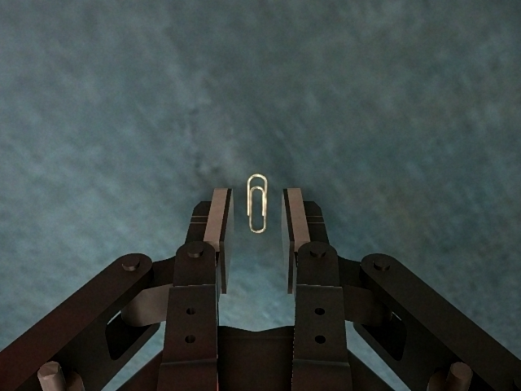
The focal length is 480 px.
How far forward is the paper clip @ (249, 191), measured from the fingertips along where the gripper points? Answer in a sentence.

Measured along the approach axis, the fingertips are short of the paper clip @ (249, 191) by 1.4 cm.

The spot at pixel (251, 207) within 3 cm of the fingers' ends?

yes

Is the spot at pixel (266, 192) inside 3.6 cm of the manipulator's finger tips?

yes

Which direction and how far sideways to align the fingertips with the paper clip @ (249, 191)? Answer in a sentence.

In the left-right direction, the paper clip @ (249, 191) is displaced from the claw by 0.3 cm to the left.

